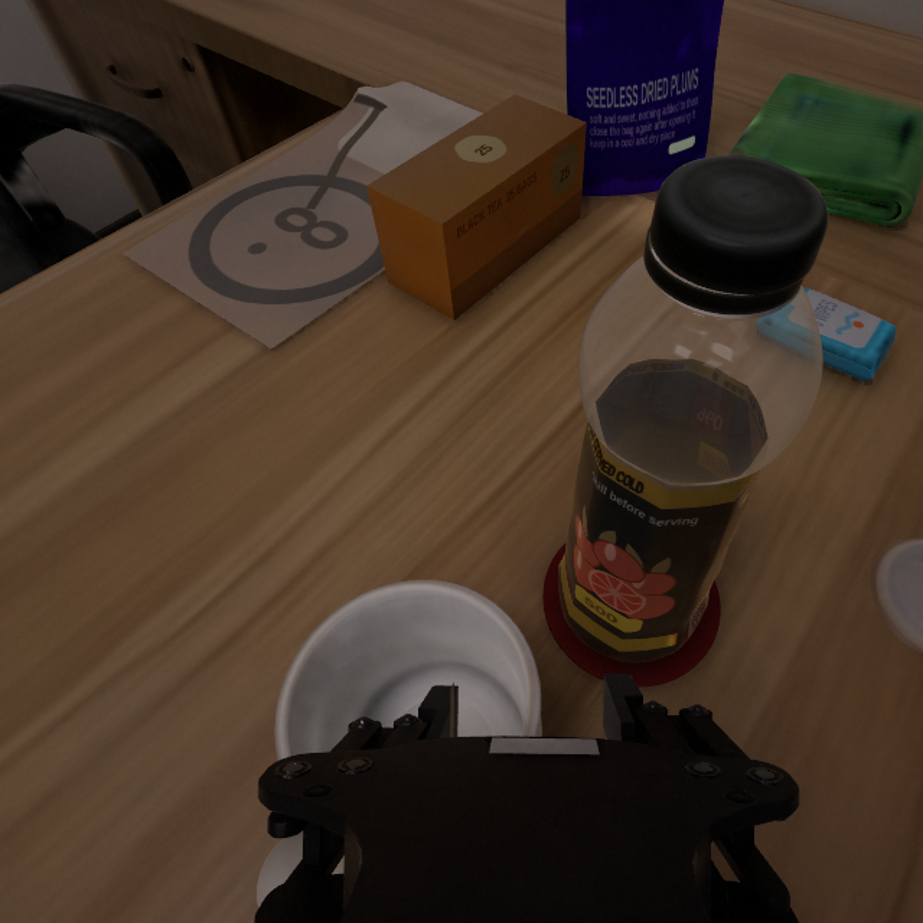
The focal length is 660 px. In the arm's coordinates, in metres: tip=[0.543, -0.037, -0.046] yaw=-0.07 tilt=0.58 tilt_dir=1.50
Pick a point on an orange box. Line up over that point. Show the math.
Orange box: pixel (491, 196)
Where the gripper would land: (530, 743)
Error right in the picture ≈ -0.027 m
Error up in the picture ≈ 0.337 m
Picture right, in the arm's axes = (cos(yaw), sin(yaw)) = (cos(-0.07), sin(-0.07)) = (0.998, -0.070)
Picture up, in the arm's axes = (-sin(yaw), cos(yaw)) = (0.070, 0.998)
Move = error right × picture right + error up × picture up = -0.027 × (0.998, -0.070) + 0.337 × (0.070, 0.998) = (-0.003, 0.338) m
Target = tip + move = (0.543, -0.037) + (-0.003, 0.338) = (0.540, 0.301) m
Length of the move = √((-0.003)² + 0.338²) = 0.338 m
Lined up to begin with (within 0.02 m)? 0.338 ≥ 0.02, so no
